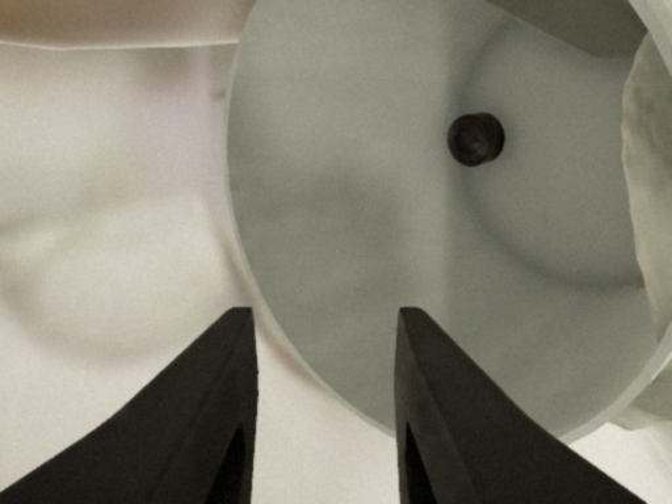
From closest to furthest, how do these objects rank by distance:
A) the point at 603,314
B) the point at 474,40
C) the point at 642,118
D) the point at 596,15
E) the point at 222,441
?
the point at 222,441, the point at 642,118, the point at 596,15, the point at 603,314, the point at 474,40

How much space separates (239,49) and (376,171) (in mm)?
64

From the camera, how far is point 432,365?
0.067 m

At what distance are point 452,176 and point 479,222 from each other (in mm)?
18

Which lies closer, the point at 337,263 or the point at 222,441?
the point at 222,441

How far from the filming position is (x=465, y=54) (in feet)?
0.697

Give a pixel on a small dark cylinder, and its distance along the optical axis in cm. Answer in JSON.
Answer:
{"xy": [483, 146], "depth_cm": 21.2}

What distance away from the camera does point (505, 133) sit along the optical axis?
217 mm

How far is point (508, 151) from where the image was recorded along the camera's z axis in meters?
0.218

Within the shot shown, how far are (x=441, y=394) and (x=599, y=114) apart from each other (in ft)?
0.526

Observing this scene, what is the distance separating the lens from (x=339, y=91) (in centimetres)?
18.7

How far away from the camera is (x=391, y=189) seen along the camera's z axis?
211mm

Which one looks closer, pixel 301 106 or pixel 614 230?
pixel 301 106

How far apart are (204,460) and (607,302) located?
163 mm

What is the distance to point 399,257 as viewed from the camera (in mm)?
205

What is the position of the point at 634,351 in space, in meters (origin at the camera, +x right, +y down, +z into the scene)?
(0.063, 0.021, 0.142)

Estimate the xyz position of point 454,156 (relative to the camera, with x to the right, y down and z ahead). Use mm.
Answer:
(39, -31, 220)

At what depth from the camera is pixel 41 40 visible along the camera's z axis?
0.139 m
